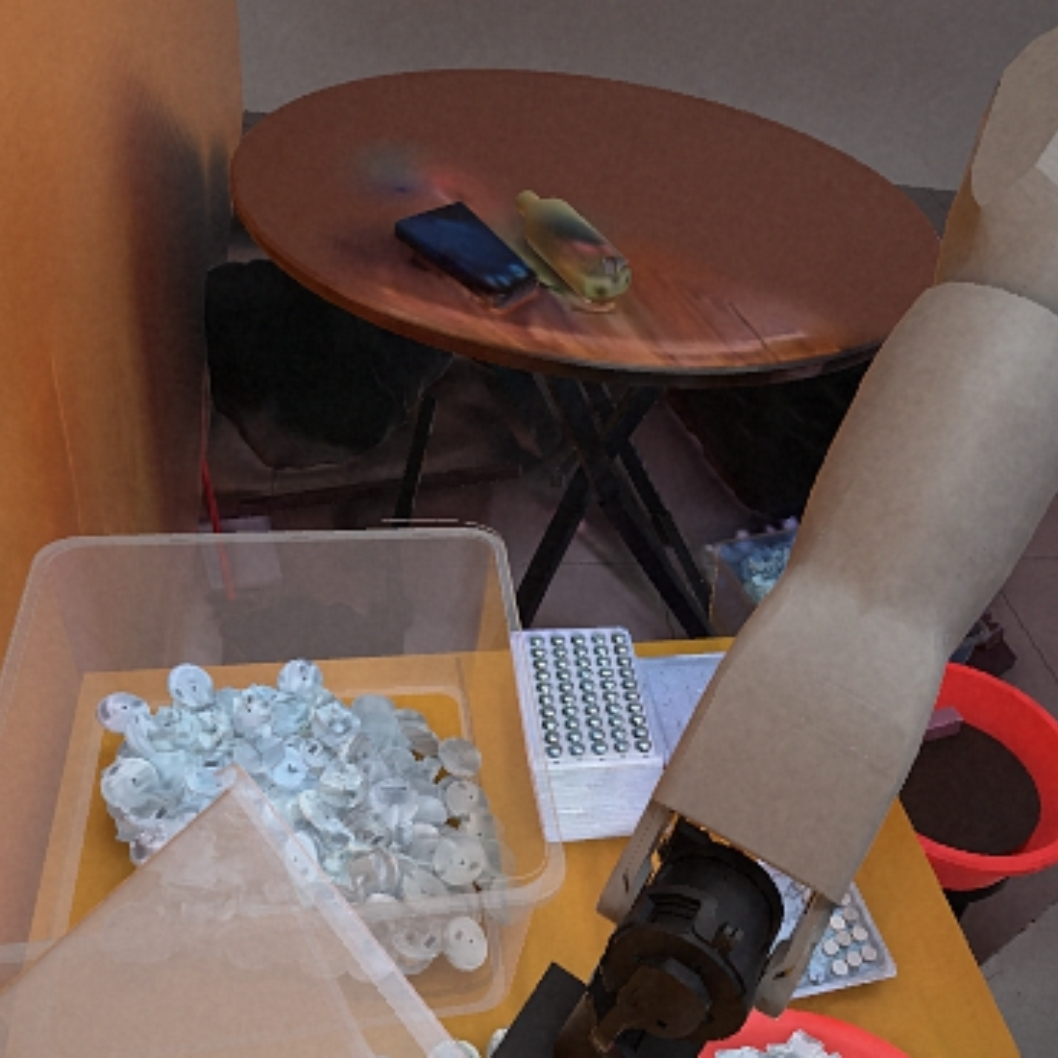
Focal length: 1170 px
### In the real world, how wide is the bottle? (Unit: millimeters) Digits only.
49

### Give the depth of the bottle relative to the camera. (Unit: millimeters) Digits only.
978

